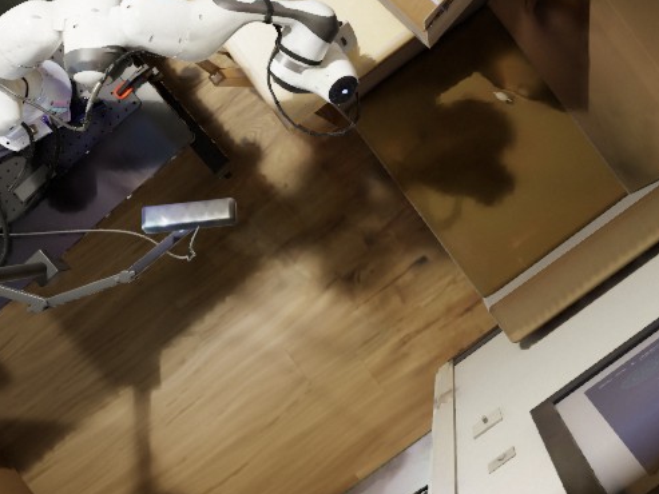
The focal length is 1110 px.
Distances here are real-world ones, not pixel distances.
The Euclidean distance from pixel (654,158) to pixel (572,44) measures 1 ft.
When pixel (54,441) and pixel (572,44) are compared by distance to the camera, the closer is pixel (572,44).
The 3D distance between pixel (615,159) and pixel (365,168) comes to 3 ft.
Out of pixel (365,168) and pixel (654,158), closest to the camera is pixel (654,158).
